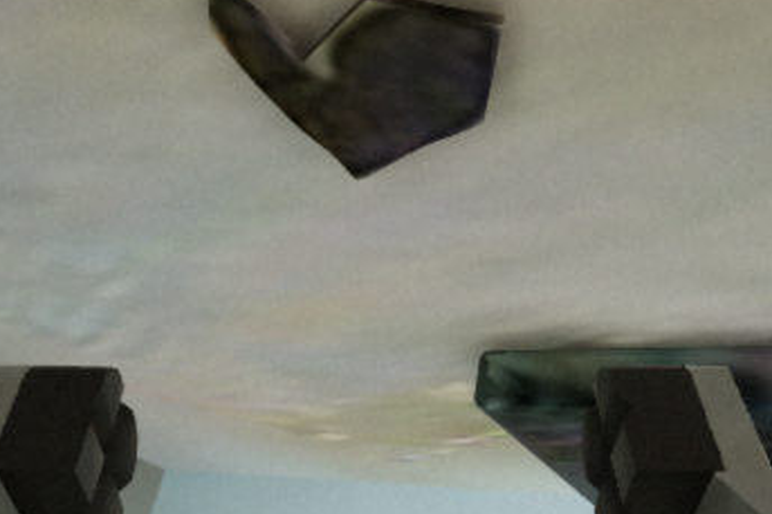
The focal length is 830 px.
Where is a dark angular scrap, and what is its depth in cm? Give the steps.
Pixel: (382, 102)
Endpoints: (235, 62), (486, 107)
Size in pixels = sqrt((486 - 235)**2 + (107 - 62)**2) = 255 px
Actual size ~ 4.5 cm
Depth = focal length * actual size / size in pixels = 830 * 4.5 / 255 = 14.6 cm
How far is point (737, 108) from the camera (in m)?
0.137
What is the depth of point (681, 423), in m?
0.091
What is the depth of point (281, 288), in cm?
24.2
